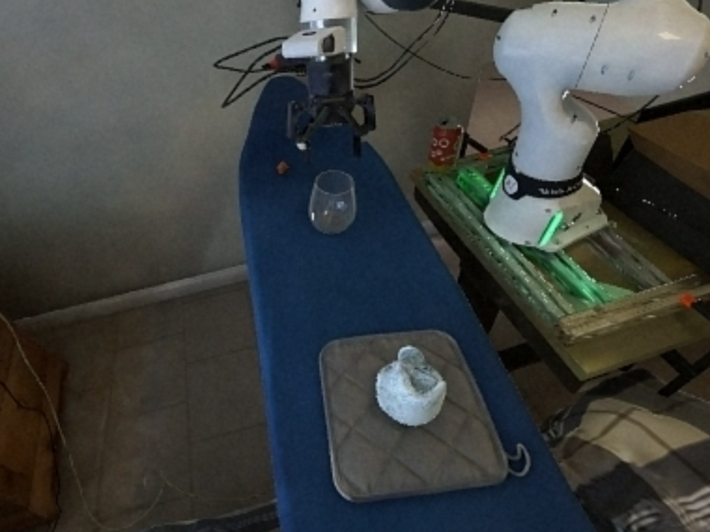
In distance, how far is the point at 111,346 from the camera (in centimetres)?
159.3

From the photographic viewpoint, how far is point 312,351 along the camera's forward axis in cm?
60.9

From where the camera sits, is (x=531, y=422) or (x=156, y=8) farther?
(x=156, y=8)

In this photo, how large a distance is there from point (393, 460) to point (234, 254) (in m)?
1.380

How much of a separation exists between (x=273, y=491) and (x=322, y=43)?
129.1 cm

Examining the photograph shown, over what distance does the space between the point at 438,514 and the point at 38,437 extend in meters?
1.378

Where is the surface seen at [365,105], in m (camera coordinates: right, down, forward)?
(0.006, -0.269, 0.668)

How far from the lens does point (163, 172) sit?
132.0 cm

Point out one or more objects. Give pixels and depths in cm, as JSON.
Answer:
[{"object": "pale towel", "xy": [413, 396], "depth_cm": 48.5}, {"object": "glass", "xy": [340, 196], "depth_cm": 70.1}]

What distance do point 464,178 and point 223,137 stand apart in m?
0.811

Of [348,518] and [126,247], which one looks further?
[126,247]

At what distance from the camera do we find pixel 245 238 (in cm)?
76.5

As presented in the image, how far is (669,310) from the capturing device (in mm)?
781

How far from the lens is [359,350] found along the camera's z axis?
60.5cm

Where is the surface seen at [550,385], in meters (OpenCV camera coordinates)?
(0.658, 0.419, 1.569)

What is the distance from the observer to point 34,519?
1108mm

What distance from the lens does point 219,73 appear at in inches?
45.58
